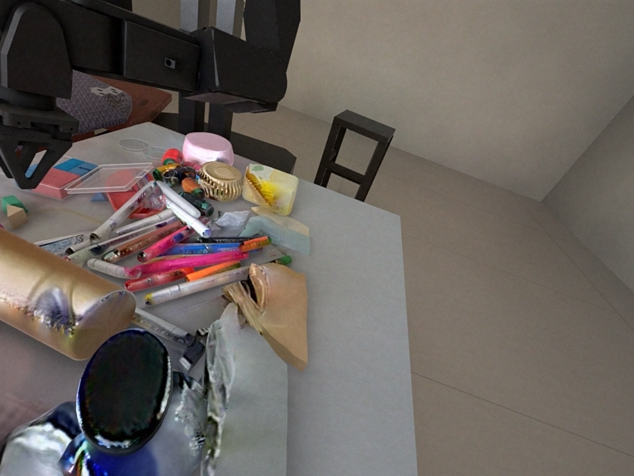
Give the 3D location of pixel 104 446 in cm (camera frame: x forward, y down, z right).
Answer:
(17.0, 12.3, -12.6)

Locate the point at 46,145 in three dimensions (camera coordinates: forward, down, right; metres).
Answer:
(0.334, -0.109, -0.316)

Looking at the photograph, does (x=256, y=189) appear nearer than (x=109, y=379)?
No

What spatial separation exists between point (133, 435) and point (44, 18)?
14.87 inches

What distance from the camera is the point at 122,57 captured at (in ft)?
1.163

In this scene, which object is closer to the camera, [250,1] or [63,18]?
[63,18]

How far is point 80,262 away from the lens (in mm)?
329

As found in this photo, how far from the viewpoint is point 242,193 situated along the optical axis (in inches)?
21.00

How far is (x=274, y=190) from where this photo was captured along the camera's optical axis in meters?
0.508

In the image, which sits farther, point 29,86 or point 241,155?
point 241,155

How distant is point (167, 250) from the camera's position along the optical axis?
14.56 inches

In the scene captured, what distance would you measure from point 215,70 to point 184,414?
1.404 feet

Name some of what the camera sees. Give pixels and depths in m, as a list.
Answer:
- clear plastic container (115,177): 0.434 m
- marker (194,211): 0.417 m
- black stool (348,120): 1.074 m
- yellow container (260,186): 0.511 m

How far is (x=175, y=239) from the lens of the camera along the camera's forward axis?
375mm

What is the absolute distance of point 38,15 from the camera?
27.0 cm

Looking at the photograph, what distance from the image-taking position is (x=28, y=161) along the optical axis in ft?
1.189

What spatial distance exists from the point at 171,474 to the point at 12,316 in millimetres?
184

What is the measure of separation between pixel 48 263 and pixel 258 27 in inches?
21.00
